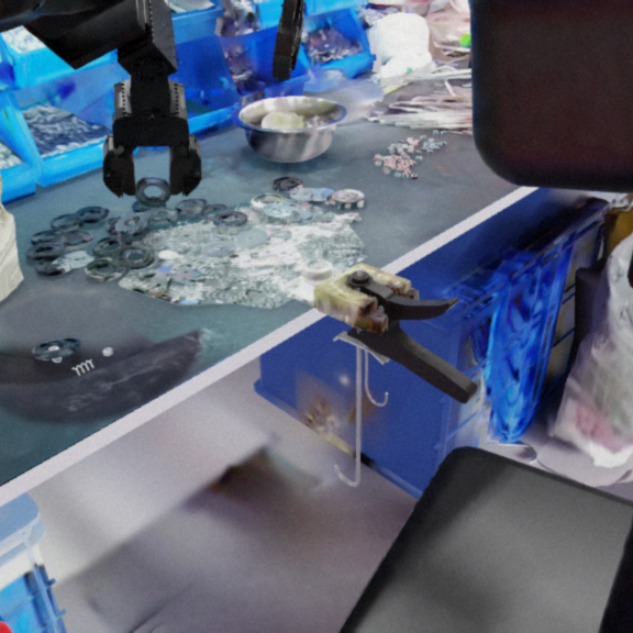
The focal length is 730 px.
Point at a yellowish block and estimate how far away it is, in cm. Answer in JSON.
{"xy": [308, 291], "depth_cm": 81.8}
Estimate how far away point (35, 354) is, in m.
0.719
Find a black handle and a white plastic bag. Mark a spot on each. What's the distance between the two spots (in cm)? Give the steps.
Black handle: pixel (457, 385), depth ≈ 73.2 cm
White plastic bag: pixel (403, 51), depth ≈ 150.9 cm
Difference across the image ≈ 62.1 cm
Depth difference = 150.9 − 73.2 = 77.7 cm
Total distance = √(difference across the image² + depth difference²) = √(62.1² + 77.7²) = 99.5 cm
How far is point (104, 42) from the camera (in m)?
0.686
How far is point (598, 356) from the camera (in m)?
1.213
